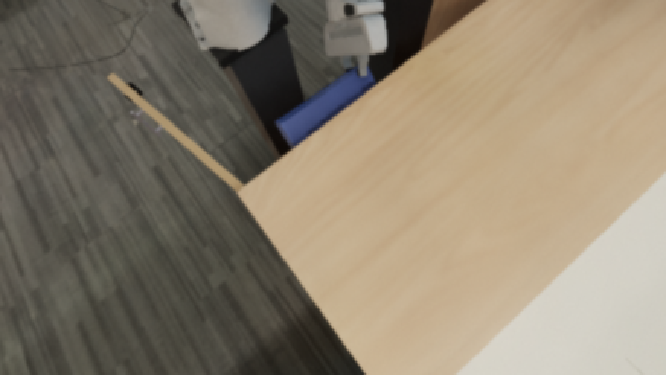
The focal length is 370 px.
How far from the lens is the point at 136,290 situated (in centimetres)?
149.2

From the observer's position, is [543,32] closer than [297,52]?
Yes

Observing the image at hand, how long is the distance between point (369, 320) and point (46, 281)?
1576mm

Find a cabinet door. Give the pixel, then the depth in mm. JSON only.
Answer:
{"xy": [224, 174], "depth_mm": 676}

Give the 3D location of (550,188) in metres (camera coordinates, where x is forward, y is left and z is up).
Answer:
(0.620, -0.341, 0.005)

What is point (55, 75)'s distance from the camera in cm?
178.6

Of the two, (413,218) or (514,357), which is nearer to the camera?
(413,218)

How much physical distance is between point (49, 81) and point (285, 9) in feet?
4.283

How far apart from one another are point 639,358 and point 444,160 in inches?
17.97

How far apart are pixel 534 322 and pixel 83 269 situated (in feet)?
5.319

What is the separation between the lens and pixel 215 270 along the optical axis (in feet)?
4.914

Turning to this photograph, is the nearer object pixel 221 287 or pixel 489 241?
pixel 489 241

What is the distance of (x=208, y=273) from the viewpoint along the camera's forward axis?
1.496 metres

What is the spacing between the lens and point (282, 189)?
2.100 feet

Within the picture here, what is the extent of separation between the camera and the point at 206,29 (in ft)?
2.137

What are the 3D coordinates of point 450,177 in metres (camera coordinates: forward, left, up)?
(0.632, -0.189, 0.022)

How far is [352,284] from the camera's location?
1.958 ft

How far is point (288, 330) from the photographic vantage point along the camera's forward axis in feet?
4.702
